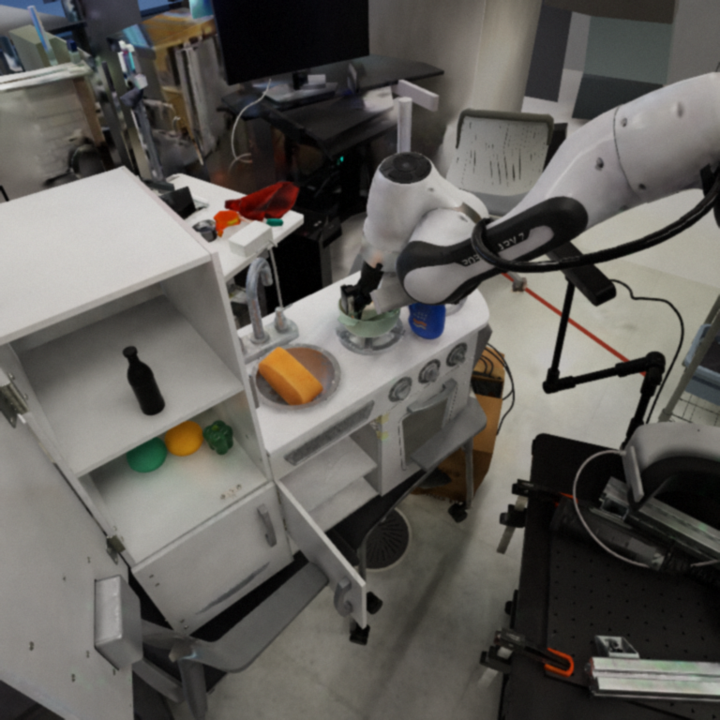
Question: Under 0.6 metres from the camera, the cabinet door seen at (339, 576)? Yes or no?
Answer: no

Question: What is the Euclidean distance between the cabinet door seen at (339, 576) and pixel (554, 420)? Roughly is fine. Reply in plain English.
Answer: Just about 1.40 metres.

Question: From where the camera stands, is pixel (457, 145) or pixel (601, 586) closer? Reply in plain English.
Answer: Pixel (601, 586) is the nearer one.

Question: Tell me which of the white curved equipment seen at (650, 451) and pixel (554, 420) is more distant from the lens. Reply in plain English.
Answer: Pixel (554, 420) is more distant.

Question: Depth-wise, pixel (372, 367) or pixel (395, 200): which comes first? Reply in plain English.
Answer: Pixel (395, 200), by the look of it.

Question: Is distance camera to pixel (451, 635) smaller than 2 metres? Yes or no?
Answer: yes

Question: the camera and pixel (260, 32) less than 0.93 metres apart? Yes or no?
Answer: no

